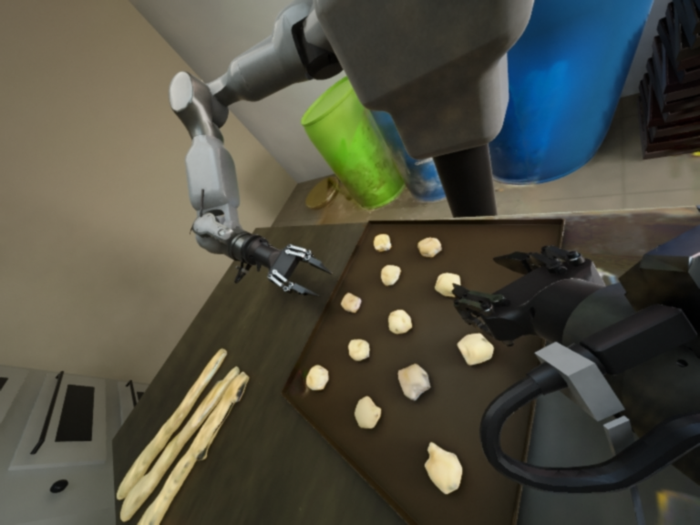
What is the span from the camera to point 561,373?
0.068 m

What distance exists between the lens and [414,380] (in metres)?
0.322

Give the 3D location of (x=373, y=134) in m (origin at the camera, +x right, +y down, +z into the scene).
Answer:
(0.176, -0.972, 1.674)

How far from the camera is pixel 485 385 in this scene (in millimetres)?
296

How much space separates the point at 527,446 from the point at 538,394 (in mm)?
267

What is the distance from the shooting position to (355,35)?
37.7 centimetres

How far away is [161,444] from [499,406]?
0.869 meters

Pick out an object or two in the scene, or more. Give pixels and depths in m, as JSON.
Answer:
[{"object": "long pale stick", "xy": [169, 452], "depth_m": 0.539}, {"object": "pale cream chunk", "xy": [446, 464], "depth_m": 0.259}]

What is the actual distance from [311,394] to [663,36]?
2.092 meters

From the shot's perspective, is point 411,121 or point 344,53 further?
point 411,121

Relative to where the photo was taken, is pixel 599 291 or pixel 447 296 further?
pixel 447 296

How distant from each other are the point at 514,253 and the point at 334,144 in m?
1.691

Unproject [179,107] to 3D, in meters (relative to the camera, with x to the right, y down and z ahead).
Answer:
(-0.406, -0.369, 0.524)

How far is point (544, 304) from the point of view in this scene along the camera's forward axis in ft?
0.492

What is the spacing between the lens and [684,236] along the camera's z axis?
64mm

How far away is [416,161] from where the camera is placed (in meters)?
1.545

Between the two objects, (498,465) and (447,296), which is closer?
(498,465)

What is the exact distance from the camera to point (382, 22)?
350 mm
